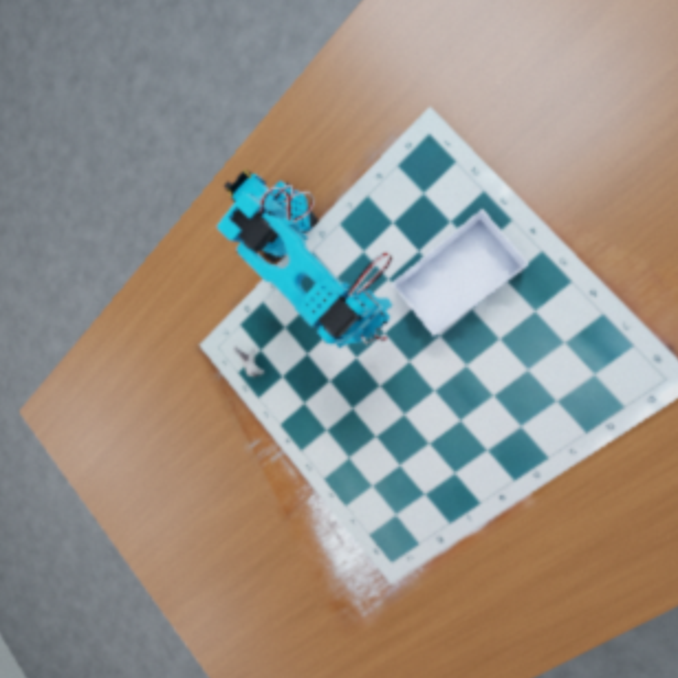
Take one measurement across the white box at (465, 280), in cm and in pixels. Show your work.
Actual span ~ 9.9 cm
Edges: (437, 246), (481, 300)
Span in the image = sqrt((481 - 437)**2 + (300 - 246)**2) = 70 px
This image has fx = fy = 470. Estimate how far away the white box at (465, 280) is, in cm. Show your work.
Depth = focal length * actual span / span in the image = 470 * 9.9 / 70 = 66.5 cm
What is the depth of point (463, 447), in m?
0.703
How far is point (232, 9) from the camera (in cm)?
149.6
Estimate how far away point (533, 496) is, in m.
0.681
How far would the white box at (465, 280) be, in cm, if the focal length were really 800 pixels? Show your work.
Depth = focal length * actual span / span in the image = 800 * 9.9 / 70 = 113.1 cm
